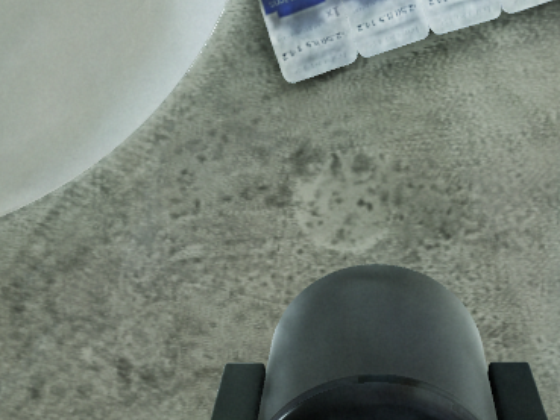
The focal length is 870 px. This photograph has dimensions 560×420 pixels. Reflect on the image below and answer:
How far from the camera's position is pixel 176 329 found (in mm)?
385

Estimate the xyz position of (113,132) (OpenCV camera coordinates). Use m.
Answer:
(-0.074, -0.034, 0.392)

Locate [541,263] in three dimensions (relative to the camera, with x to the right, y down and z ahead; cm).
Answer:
(11.2, 2.3, 36.3)

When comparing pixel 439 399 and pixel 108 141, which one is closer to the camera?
pixel 439 399

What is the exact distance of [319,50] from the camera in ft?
1.09

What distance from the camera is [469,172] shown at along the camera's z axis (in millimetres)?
353

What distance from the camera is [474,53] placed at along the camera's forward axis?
0.34 metres

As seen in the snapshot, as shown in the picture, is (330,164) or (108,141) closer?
(330,164)

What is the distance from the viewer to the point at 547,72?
33.9cm

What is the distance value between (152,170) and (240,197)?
0.04 meters

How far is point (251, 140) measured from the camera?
0.36 metres

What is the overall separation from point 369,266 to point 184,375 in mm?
239

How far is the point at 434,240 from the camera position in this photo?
0.36m

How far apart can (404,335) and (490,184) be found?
0.23 metres

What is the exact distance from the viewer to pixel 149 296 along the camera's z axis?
381 millimetres

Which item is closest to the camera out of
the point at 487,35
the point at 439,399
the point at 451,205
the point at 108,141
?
the point at 439,399

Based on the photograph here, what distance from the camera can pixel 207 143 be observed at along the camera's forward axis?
0.36 meters

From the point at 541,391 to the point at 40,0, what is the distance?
31.4cm

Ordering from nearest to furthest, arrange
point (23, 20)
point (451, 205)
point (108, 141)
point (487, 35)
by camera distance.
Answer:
point (487, 35) → point (451, 205) → point (108, 141) → point (23, 20)

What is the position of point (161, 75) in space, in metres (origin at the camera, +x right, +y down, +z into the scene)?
(-0.052, -0.059, 0.386)

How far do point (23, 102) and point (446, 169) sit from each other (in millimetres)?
216

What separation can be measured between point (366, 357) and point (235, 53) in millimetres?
231

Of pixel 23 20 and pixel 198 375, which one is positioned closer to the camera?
pixel 198 375
